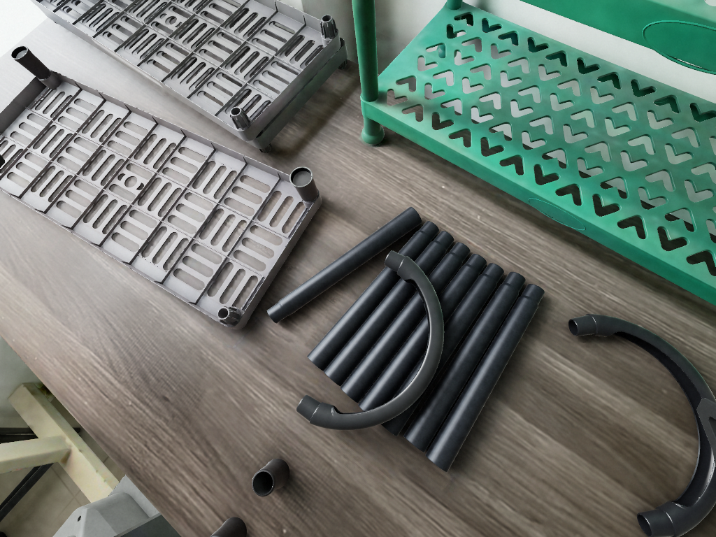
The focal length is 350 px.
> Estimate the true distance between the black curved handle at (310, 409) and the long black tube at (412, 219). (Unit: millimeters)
235mm.
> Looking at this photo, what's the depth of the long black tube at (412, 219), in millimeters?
416mm.
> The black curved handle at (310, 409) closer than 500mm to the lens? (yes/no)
Yes.
